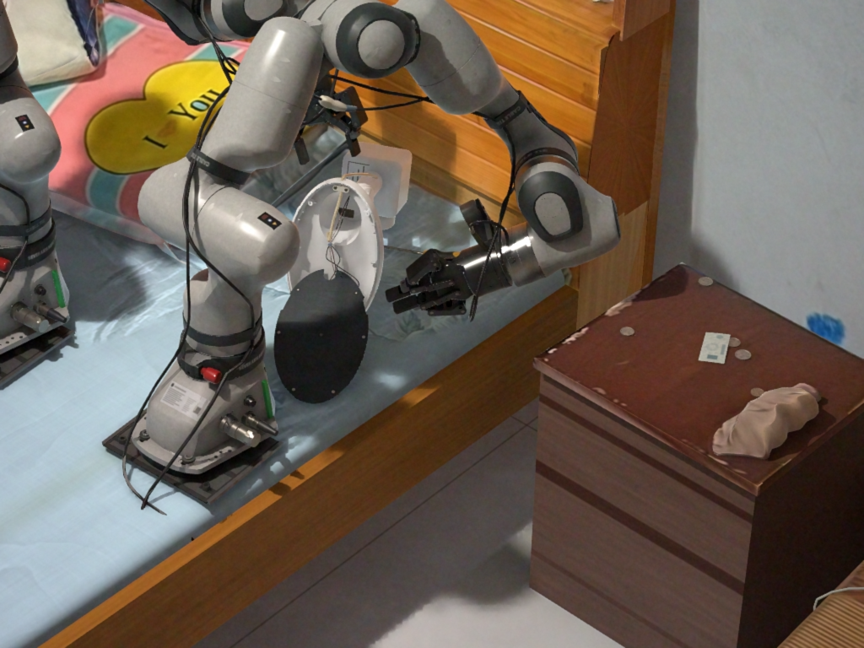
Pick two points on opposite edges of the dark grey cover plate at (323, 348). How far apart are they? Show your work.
True size: about 14.4 cm
Edges: (275, 328), (367, 344)
Size in pixels = sqrt((367 - 275)^2 + (344 - 328)^2) = 93 px
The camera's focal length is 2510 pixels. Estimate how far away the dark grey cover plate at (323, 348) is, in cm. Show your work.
Depth = focal length * true size / size in pixels = 2510 * 14.4 / 93 = 388.6 cm
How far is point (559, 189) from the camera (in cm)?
362.8
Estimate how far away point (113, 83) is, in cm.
417.2
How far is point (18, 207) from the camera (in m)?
3.723
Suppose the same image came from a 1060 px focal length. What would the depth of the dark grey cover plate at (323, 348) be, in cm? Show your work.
Depth = focal length * true size / size in pixels = 1060 * 14.4 / 93 = 164.1 cm
